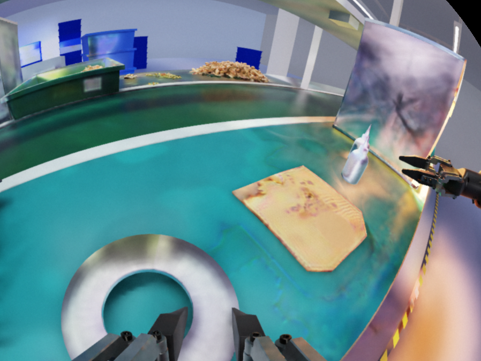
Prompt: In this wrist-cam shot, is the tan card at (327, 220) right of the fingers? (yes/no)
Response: yes

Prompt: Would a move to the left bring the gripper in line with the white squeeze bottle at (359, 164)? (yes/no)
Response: no

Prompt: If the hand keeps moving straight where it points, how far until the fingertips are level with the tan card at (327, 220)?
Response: 108 mm

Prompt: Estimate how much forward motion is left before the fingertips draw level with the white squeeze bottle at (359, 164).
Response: 151 mm

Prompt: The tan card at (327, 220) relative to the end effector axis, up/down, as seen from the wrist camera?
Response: up by 70 mm

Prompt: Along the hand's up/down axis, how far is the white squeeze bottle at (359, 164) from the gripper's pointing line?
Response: up by 167 mm

